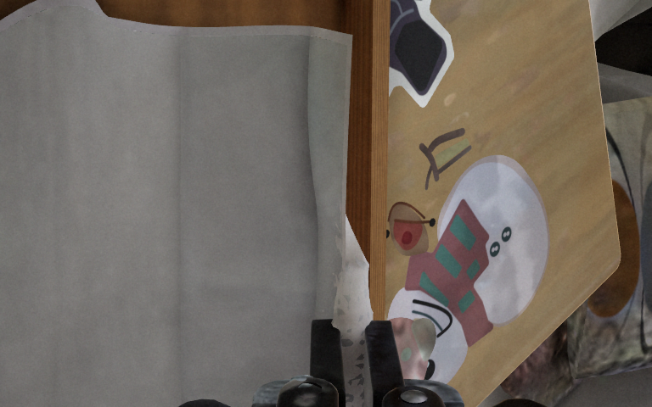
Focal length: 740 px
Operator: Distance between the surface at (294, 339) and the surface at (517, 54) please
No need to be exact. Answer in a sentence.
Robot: The segment joining the surface at (294, 339) and the surface at (517, 54) has a length of 20 centimetres.
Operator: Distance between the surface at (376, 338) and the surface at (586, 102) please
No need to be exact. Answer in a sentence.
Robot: The segment joining the surface at (376, 338) and the surface at (586, 102) has a length of 26 centimetres.
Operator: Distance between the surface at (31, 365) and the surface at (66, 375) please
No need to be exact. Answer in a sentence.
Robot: The segment joining the surface at (31, 365) and the surface at (66, 375) has a length of 1 centimetre.
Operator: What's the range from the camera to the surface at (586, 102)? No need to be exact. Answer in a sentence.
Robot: From where the picture was taken, the surface at (586, 102) is about 39 centimetres away.
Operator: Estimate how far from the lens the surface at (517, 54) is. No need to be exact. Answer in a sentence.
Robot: The surface at (517, 54) has a depth from the camera of 34 centimetres.
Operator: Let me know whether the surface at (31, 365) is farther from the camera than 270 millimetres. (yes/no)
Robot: No
